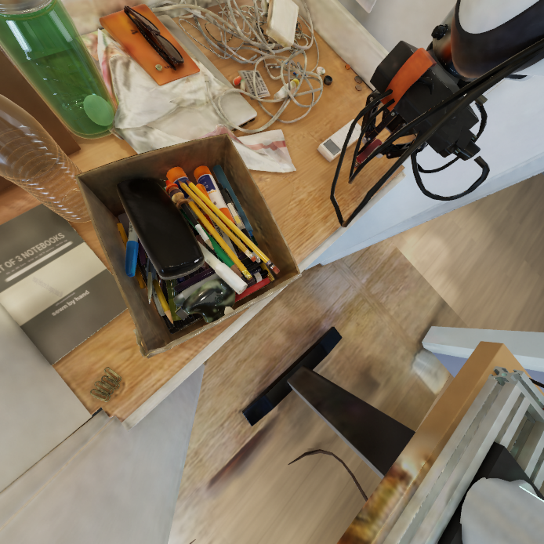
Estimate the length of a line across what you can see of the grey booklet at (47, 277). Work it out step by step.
Physical span ≈ 21.5 cm
Edges: (3, 223), (93, 333)
Span in the image = √((93 - 3)² + (333 - 223)²) = 142 px
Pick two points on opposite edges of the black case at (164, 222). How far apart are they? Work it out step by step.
Physical span ≈ 6.3 cm
Edges: (137, 236), (182, 214)
Span in the image = √((182 - 137)² + (236 - 214)²) = 50 px
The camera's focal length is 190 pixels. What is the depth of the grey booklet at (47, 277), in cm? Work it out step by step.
Distance from the camera = focal length · physical span / span in the image = 190 · 21.5 / 142 = 28.8 cm
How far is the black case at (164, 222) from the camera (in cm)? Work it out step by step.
Distance from the camera = focal length · physical span / span in the image = 190 · 6.3 / 50 = 23.9 cm
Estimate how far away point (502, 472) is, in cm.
31.0
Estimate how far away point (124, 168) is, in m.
0.240
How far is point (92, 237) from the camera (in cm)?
30.8
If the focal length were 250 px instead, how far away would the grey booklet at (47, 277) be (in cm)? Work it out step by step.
Distance from the camera = focal length · physical span / span in the image = 250 · 21.5 / 142 = 37.9 cm
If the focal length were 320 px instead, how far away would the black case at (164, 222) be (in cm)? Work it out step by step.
Distance from the camera = focal length · physical span / span in the image = 320 · 6.3 / 50 = 40.3 cm
